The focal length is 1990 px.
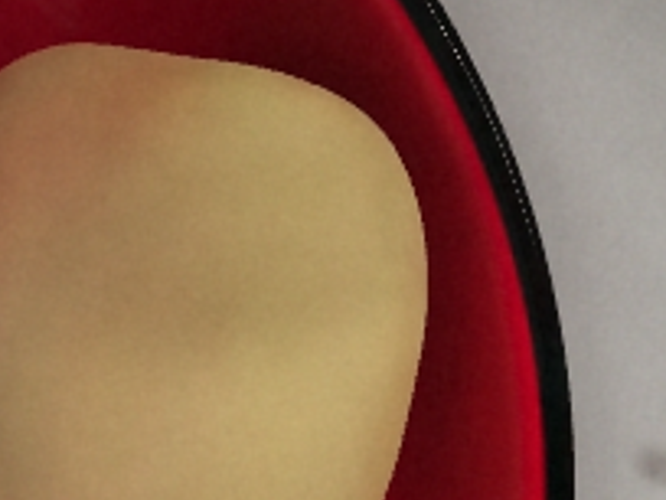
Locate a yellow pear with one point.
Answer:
(21, 334)

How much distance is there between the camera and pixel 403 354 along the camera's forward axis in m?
0.248

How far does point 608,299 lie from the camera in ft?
0.995

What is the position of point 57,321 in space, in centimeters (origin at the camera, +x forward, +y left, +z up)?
(22.4, 3.1, -0.8)

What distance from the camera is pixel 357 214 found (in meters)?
0.238

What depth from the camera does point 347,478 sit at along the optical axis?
244 mm

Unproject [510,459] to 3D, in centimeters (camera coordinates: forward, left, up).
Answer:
(26.8, -2.4, -2.8)

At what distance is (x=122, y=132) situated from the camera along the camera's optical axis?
23.0 centimetres

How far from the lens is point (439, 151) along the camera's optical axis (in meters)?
0.266

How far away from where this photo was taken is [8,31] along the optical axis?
0.284 meters

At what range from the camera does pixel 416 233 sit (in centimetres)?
25.1
